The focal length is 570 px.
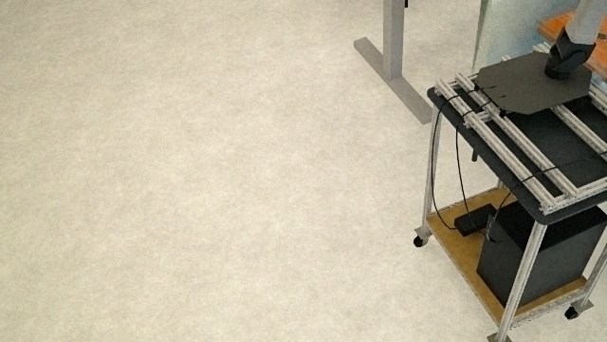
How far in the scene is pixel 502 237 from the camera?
151.9 centimetres

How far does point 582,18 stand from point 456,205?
80.2 cm

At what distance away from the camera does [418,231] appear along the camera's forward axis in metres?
1.990

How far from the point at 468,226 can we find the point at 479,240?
5.9 centimetres

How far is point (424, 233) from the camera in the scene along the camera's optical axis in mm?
1976

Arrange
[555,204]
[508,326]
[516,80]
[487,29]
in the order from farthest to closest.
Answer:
[487,29]
[508,326]
[516,80]
[555,204]

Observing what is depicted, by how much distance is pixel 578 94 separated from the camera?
1.379 metres

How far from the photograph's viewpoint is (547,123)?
4.619 feet

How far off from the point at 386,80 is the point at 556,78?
124.2 cm

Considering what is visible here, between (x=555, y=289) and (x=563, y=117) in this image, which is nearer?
(x=563, y=117)

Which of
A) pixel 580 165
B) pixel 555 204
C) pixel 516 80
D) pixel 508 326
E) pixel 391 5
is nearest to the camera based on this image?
pixel 555 204

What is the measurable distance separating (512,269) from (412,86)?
121.5 centimetres

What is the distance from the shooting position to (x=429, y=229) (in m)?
1.972

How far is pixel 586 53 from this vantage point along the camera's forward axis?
53.41 inches

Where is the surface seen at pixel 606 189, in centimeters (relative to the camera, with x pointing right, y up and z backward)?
(66.7, -4.1, -125.6)

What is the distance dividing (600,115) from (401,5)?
111.8 centimetres

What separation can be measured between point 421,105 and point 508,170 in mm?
1183

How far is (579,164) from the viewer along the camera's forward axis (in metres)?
1.313

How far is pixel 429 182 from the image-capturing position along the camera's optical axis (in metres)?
1.777

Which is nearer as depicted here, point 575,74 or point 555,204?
point 555,204

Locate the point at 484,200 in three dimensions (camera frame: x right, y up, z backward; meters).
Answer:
(0.611, -0.101, -1.931)

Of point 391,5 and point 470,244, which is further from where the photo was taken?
point 391,5

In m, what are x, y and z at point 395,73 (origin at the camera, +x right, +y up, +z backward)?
(0.419, 0.440, -2.584)
